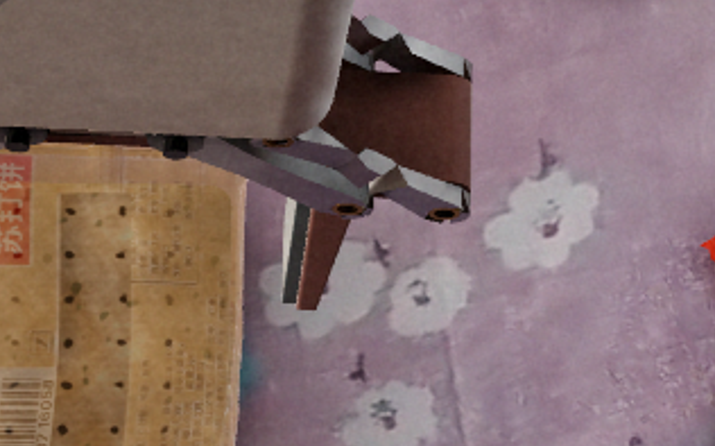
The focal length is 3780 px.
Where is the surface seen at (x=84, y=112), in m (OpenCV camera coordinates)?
(-0.048, -0.019, 0.662)

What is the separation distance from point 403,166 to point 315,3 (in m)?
0.10

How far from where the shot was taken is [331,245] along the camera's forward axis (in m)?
0.74

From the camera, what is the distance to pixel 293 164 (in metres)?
0.70

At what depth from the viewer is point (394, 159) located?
712 mm

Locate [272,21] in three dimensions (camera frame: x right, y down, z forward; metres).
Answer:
(-0.014, -0.033, 0.624)

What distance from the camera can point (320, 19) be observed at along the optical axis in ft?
2.05

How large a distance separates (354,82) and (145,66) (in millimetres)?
83

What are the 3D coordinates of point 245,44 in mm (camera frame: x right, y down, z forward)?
(-19, -30, 633)

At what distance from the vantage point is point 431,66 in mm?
718

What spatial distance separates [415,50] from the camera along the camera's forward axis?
2.340 feet

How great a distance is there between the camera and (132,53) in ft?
2.09

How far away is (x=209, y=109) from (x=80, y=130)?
0.04 metres

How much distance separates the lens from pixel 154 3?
618mm

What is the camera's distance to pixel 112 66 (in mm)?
643
